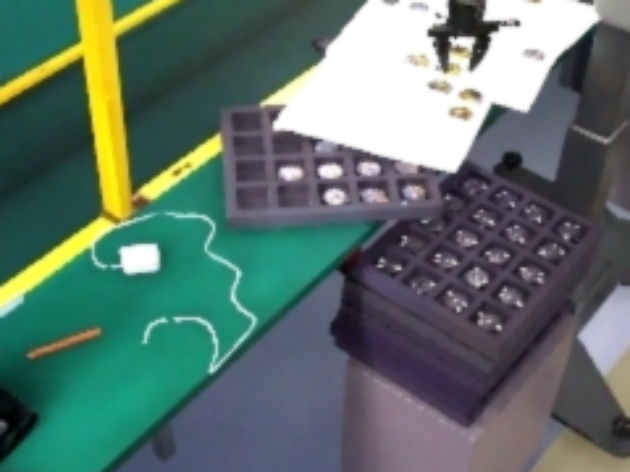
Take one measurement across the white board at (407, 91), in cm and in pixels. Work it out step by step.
Physical span: about 38.4 cm
Edge pixels: (315, 68), (487, 111)
Apparent span = sqrt((487 - 315)^2 + (111 - 68)^2) = 177 px
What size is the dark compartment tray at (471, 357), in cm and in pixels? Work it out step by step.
Physical span: about 49.7 cm
Edge pixels: (399, 387), (524, 189)
Apparent span = sqrt((524 - 399)^2 + (387 - 189)^2) = 234 px
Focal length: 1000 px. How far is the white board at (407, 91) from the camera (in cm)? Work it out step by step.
Depth = focal length * physical span / apparent span = 1000 * 38.4 / 177 = 216.9 cm
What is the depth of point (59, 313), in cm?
173.1
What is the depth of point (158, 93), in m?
2.19
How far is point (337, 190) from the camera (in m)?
1.95
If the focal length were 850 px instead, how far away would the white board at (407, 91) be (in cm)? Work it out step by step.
Depth = focal length * physical span / apparent span = 850 * 38.4 / 177 = 184.4 cm
